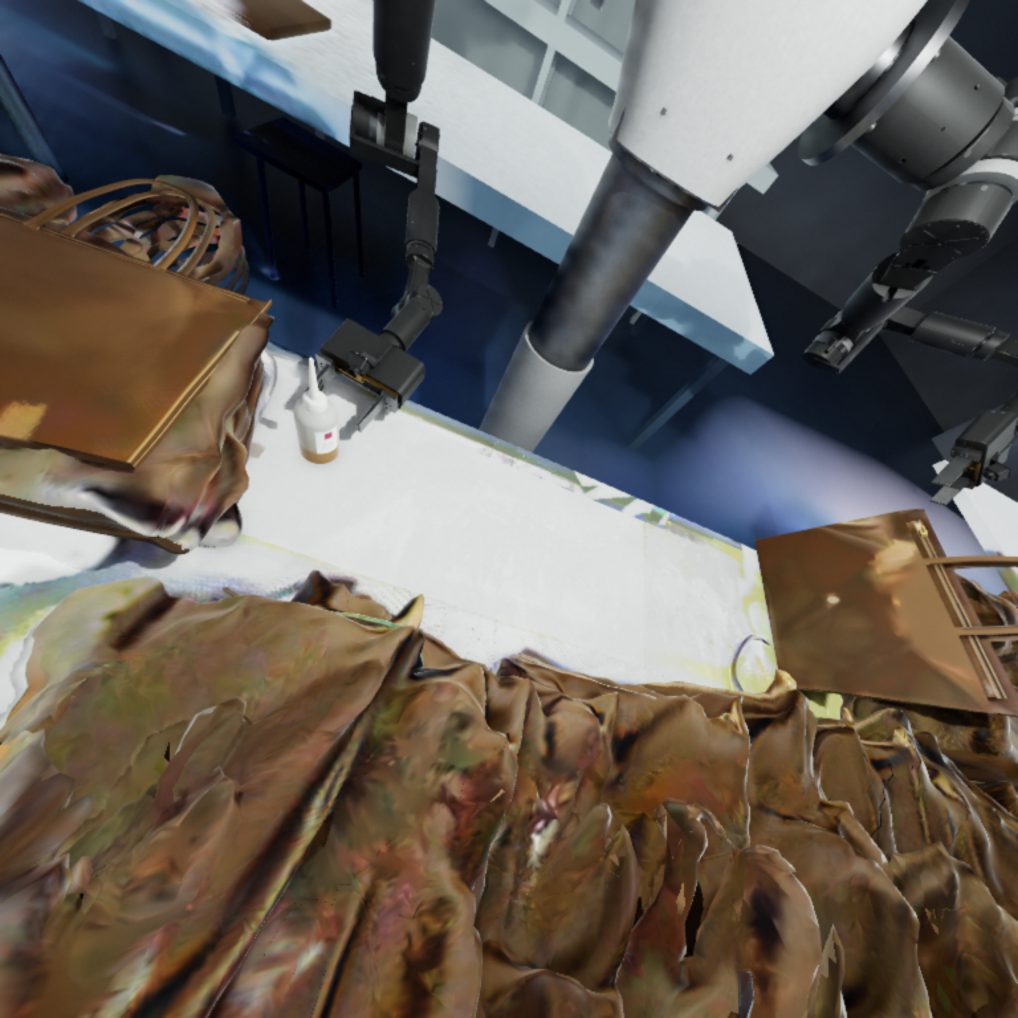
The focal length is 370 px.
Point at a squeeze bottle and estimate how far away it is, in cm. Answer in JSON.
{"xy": [314, 431], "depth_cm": 50.2}
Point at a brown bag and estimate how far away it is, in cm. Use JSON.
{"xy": [903, 609], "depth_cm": 65.6}
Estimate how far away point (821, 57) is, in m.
0.40
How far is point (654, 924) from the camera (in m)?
0.34
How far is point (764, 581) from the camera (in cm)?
82.5
